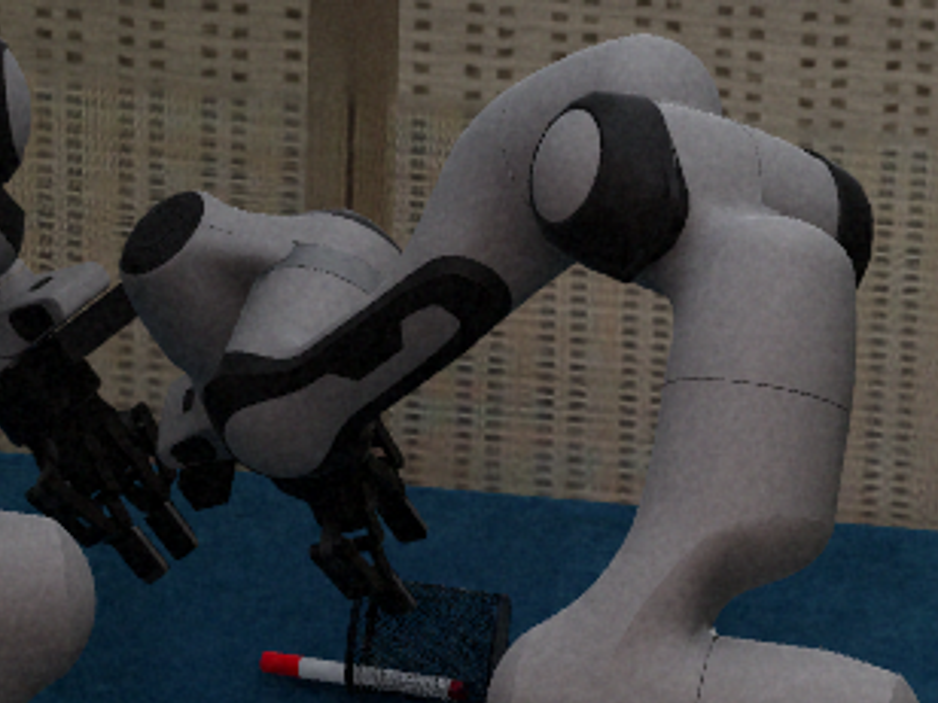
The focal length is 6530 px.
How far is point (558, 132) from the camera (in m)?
3.80
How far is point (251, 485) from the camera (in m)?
4.74
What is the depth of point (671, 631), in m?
3.73
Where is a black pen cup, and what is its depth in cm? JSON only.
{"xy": [452, 604], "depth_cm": 449.6}
